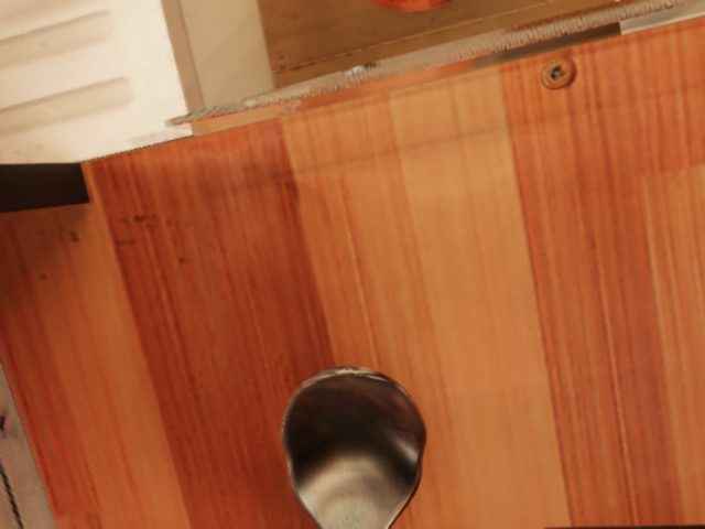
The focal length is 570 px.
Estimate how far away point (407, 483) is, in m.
0.129
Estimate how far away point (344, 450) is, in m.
0.129
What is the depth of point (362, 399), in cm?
12.3
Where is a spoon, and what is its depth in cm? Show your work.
Position in the image: (340, 483)
Edges: (282, 447), (424, 447)
Apparent span = 424 − 282 = 142 px
Actual span ≈ 3.1 cm
Distance from the camera = focal length × actual span ÷ apparent span = 570 × 3.1 ÷ 142 = 12.4 cm
